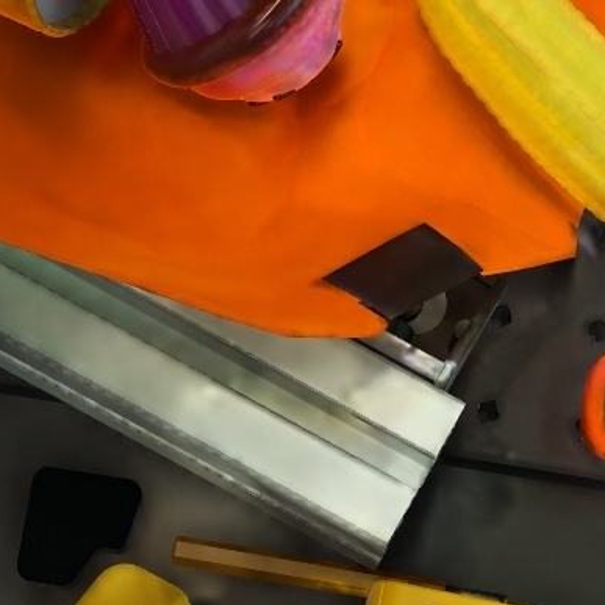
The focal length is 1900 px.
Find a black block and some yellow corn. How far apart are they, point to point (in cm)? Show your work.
Black block: at (93, 515), depth ≈ 45.9 cm
Yellow corn: at (526, 71), depth ≈ 44.6 cm
Offset in the image plane ≈ 14.8 cm
Depth offset = 45.9 − 44.6 = 1.3 cm
Total distance = √(offset in the image plane² + depth offset²) = √(14.8² + 1.3²) = 14.9 cm
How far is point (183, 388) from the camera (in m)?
0.427
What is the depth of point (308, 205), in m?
0.433
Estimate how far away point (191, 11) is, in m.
0.403
